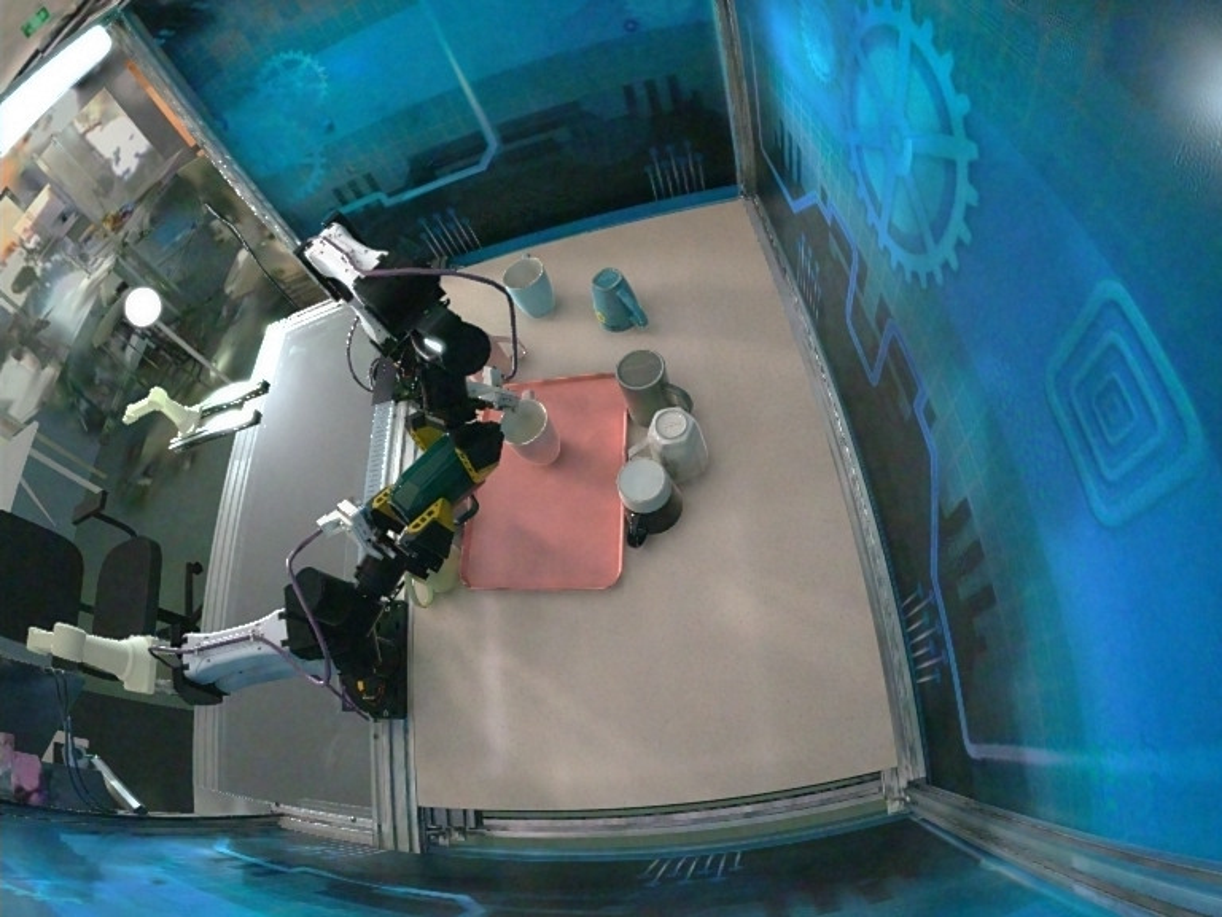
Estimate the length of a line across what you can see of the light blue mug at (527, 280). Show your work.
Real span ≈ 12.0 cm
Edge pixels: (515, 262), (549, 313)
Span in pixels = √((549 - 515)² + (313 - 262)²) = 61 px
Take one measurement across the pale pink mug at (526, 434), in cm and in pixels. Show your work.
Real span ≈ 7.6 cm
Edge pixels: (509, 447), (550, 418)
Span in pixels = √((550 - 509)² + (447 - 418)²) = 50 px
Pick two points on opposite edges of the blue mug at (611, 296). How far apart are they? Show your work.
Real span ≈ 11.7 cm
Edge pixels: (599, 272), (628, 329)
Span in pixels = √((628 - 599)² + (329 - 272)²) = 64 px
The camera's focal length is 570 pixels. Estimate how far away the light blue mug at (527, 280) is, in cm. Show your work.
Distance = focal length × real span / span in pixels = 570 × 12.0 / 61 = 112.1 cm
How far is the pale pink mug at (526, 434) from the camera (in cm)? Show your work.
Distance = focal length × real span / span in pixels = 570 × 7.6 / 50 = 86.6 cm
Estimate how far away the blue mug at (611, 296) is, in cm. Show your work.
Distance = focal length × real span / span in pixels = 570 × 11.7 / 64 = 104.2 cm
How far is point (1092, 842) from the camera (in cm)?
20.3
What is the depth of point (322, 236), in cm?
65.3
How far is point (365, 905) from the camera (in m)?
0.41
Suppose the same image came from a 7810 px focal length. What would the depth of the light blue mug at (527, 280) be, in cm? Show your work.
Distance = focal length × real span / span in pixels = 7810 × 12.0 / 61 = 1536.4 cm
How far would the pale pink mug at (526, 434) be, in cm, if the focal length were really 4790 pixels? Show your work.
Distance = focal length × real span / span in pixels = 4790 × 7.6 / 50 = 728.1 cm
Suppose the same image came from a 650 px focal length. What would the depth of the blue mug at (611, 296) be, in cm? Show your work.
Distance = focal length × real span / span in pixels = 650 × 11.7 / 64 = 118.8 cm
